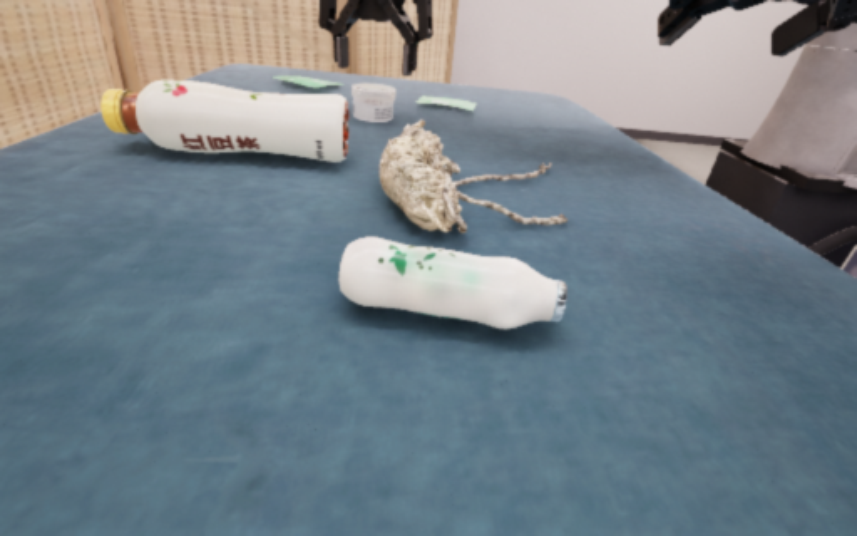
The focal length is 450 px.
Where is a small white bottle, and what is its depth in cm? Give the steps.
Pixel: (400, 267)
Edge pixels: (340, 268), (555, 300)
Size in pixels = √((555 − 340)² + (300 − 268)²) = 217 px
Physical size ≈ 11.2 cm
Depth = focal length × physical size / size in pixels = 450 × 11.2 / 217 = 23.2 cm
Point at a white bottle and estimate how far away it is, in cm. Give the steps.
Pixel: (255, 114)
Edge pixels: (119, 111), (347, 127)
Size in pixels = √((347 − 119)² + (127 − 111)²) = 229 px
Physical size ≈ 20.5 cm
Depth = focal length × physical size / size in pixels = 450 × 20.5 / 229 = 40.3 cm
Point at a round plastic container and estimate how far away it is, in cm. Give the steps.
Pixel: (384, 109)
Edge pixels: (353, 108), (392, 112)
Size in pixels = √((392 − 353)² + (112 − 108)²) = 39 px
Physical size ≈ 5.3 cm
Depth = focal length × physical size / size in pixels = 450 × 5.3 / 39 = 61.2 cm
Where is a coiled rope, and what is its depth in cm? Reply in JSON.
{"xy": [404, 173], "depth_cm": 33.9}
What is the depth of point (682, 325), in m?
0.267
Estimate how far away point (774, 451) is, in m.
0.193
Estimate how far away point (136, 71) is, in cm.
100.6
